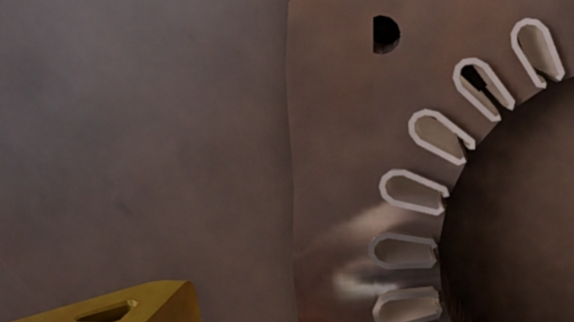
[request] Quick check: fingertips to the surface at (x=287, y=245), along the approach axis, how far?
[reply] 4.5 centimetres in the pointing direction.
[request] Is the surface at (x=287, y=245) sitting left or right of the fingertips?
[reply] left
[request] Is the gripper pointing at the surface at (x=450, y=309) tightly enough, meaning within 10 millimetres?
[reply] No.
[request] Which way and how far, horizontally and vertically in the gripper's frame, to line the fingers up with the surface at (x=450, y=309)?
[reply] You'd move 0.8 centimetres to the right and 2.7 centimetres down.
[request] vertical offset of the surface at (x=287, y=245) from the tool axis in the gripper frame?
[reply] For the arm to point straight at the surface at (x=287, y=245), its up/down shift in the tool frame is 2.8 centimetres down.
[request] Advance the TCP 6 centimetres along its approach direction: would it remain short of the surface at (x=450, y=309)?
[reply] No.
